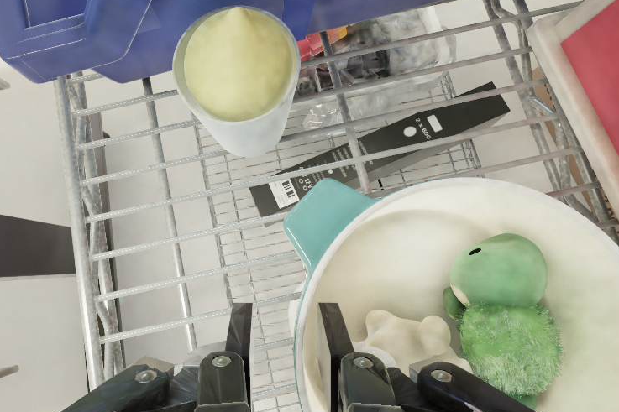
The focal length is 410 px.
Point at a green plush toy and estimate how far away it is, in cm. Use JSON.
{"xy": [525, 335], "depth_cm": 16.6}
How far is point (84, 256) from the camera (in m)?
0.21
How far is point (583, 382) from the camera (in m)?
0.17
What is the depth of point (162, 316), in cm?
88.7
